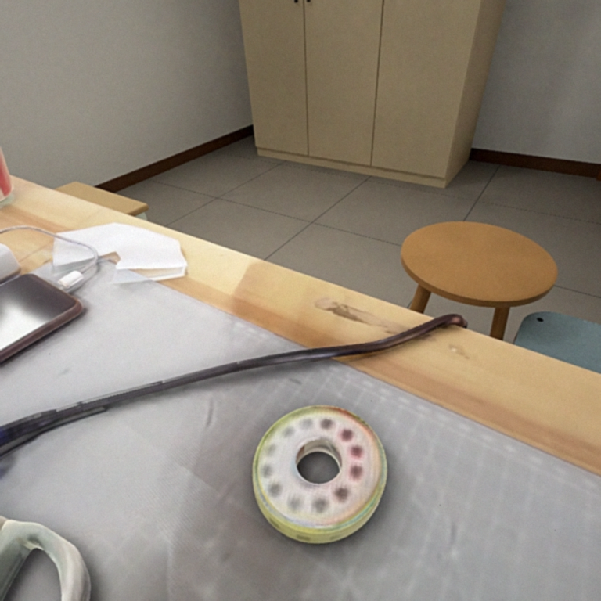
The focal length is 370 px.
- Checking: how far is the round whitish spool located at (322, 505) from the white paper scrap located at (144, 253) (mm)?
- About 246 millimeters
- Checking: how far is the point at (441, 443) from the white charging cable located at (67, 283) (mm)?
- About 268 millimeters
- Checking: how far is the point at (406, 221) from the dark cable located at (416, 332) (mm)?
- About 1783 millimeters
